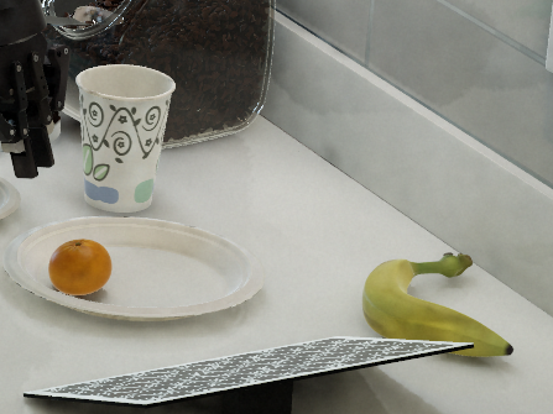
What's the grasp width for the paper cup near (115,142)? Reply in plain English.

It's about 0.07 m across.

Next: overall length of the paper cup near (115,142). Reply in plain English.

I'd guess 0.14 m.

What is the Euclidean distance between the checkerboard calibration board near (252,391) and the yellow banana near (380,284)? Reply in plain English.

Somewhere around 0.27 m.

